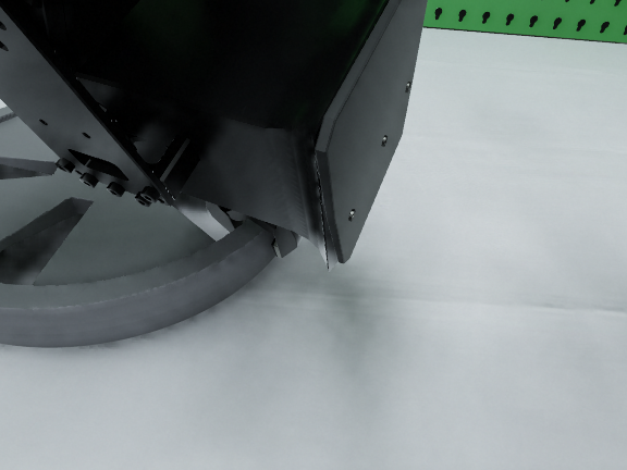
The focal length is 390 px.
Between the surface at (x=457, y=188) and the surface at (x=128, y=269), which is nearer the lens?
The surface at (x=128, y=269).
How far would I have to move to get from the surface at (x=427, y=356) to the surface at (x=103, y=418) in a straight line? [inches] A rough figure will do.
7 inches.
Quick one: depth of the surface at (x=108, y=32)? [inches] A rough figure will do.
4 inches.
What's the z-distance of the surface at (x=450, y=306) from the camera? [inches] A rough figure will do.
11 inches.
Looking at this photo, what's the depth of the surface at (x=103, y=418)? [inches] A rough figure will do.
8 inches.
